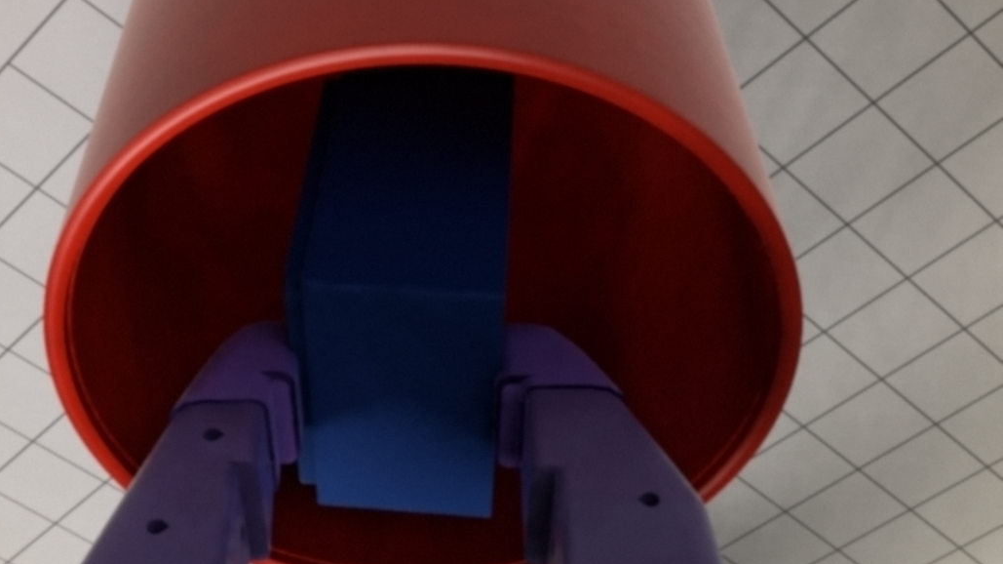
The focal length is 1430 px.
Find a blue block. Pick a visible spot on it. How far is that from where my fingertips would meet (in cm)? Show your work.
Where the fingertips would meet: at (442, 343), depth ≈ 13.3 cm
Blue block: at (413, 197), depth ≈ 12.6 cm
Ahead = object depth − fingertip depth = 12.6 − 13.3 = -0.7 cm
Right of the fingertips ≈ -0.3 cm
Down from the fingertips ≈ -1.4 cm
Straight-line distance = √(ahead² + right² + down²) = √((-0.7)² + (-0.3)² + (-1.4)²) = 1.6 cm
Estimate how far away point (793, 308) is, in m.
0.12
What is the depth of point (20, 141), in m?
0.23
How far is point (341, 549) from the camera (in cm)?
14.8
